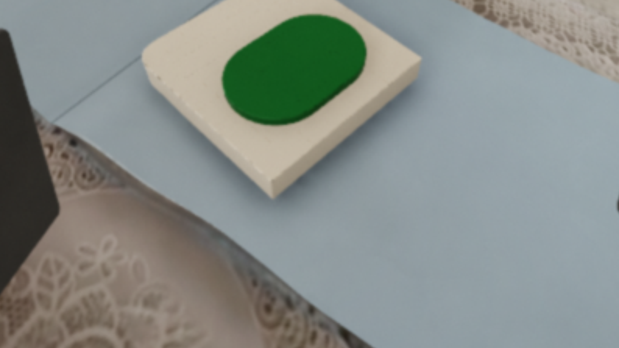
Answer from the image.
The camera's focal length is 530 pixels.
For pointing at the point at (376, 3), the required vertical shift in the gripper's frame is down.
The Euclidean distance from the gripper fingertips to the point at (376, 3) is 0.139 m.
